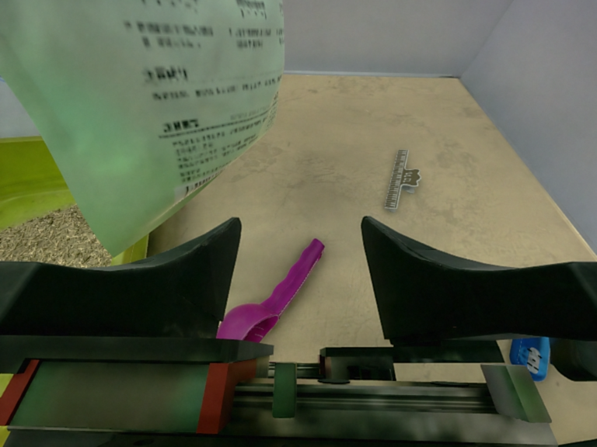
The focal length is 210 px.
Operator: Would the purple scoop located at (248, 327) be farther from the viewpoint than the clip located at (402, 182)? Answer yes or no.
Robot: No.
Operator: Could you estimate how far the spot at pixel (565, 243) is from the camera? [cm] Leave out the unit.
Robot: 34.1
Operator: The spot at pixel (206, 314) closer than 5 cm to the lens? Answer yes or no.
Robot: No.
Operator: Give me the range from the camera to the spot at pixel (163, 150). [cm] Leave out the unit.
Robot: 12.0
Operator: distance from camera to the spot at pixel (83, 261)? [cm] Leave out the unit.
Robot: 27.2
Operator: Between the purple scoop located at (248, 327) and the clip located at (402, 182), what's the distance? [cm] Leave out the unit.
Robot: 32.6
